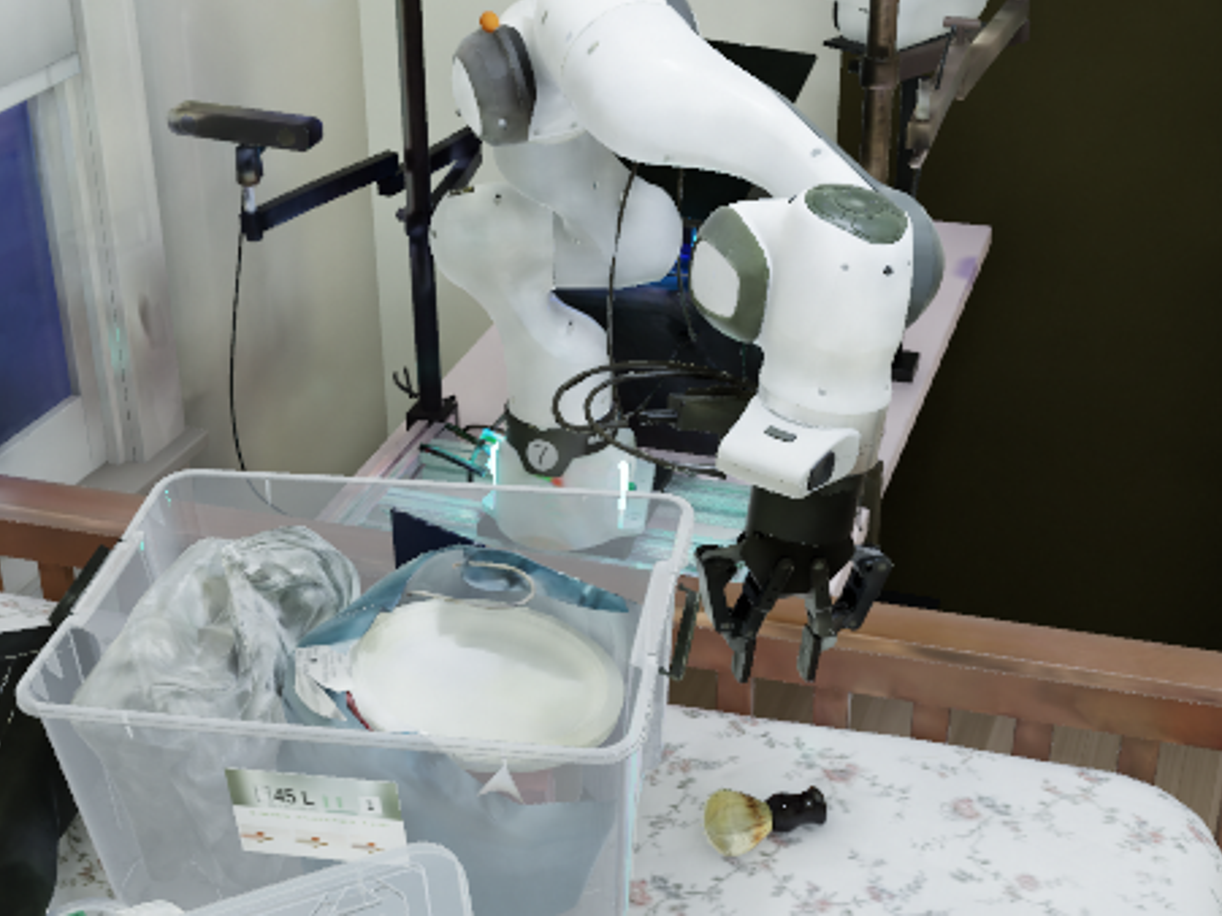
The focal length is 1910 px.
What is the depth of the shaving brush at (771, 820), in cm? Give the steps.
Physical span ≈ 11.4 cm
Opposite edges: (704, 823), (826, 819)
Apparent span = √((826 − 704)² + (823 − 819)²) = 122 px
Depth = focal length × physical span ÷ apparent span = 1910 × 11.4 ÷ 122 = 178.5 cm
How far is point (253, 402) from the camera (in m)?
3.182
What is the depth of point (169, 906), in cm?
153.8
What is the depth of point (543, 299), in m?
1.949
